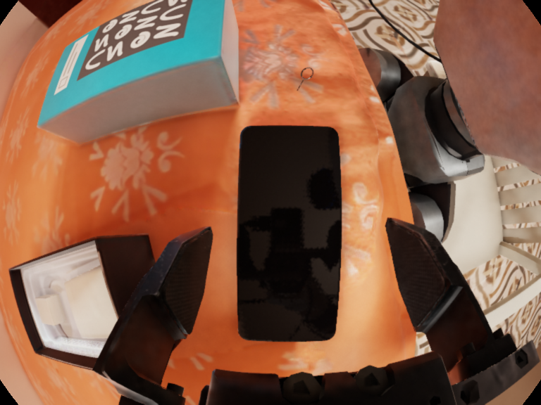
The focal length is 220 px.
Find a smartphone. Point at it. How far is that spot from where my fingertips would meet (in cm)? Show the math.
Where the fingertips would meet: at (299, 228), depth ≈ 10.3 cm
Smartphone: at (303, 275), depth ≈ 14.5 cm
Forward = object depth - fingertip depth = 14.5 - 10.3 = 4.2 cm
Right of the fingertips ≈ 0.9 cm
Down from the fingertips ≈ 3.7 cm
Straight-line distance = sqrt(forward^2 + right^2 + down^2) = sqrt(4.2^2 + 0.9^2 + 3.7^2) = 5.7 cm
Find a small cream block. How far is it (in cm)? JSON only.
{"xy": [51, 306], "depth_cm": 12.1}
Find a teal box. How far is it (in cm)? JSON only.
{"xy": [141, 50], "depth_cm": 11.0}
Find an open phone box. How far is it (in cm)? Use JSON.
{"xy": [117, 264], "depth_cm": 11.5}
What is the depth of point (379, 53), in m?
0.24
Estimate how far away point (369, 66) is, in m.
0.25
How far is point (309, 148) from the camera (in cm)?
15.2
